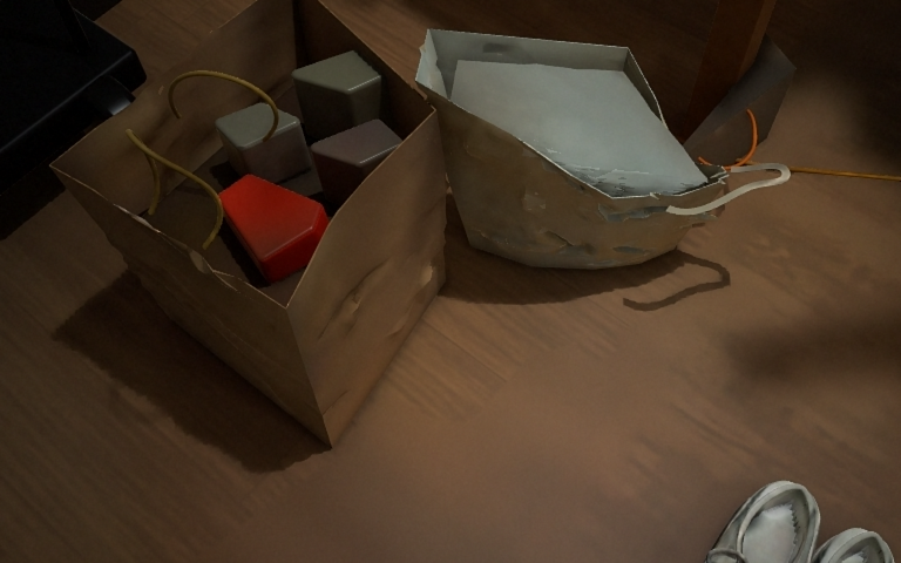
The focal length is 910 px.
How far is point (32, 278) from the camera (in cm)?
117.8
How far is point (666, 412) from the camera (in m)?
1.060
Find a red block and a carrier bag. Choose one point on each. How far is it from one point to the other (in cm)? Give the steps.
Red block: at (263, 217), depth: about 90.4 cm
Carrier bag: at (543, 136), depth: about 93.1 cm
Difference across the image: about 29.3 cm
Depth difference = 93.1 - 90.4 = 2.7 cm
Total distance = sqrt(difference across the image^2 + depth difference^2) = sqrt(29.3^2 + 2.7^2) = 29.4 cm
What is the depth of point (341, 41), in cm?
97.1
